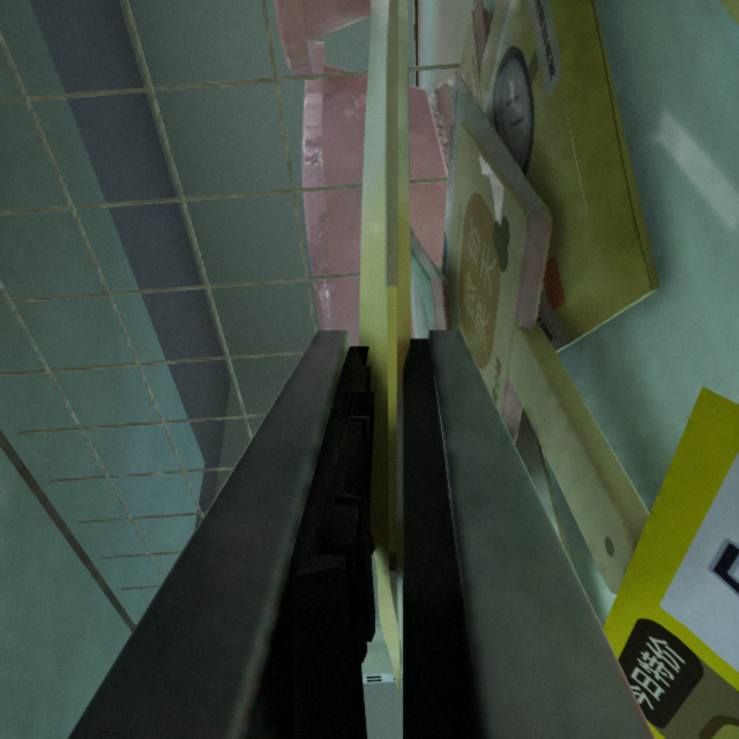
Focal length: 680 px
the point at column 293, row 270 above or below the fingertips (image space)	above
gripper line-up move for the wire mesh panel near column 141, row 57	13 cm to the left, 7 cm up
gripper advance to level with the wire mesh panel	29 cm
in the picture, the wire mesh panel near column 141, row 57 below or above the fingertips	above
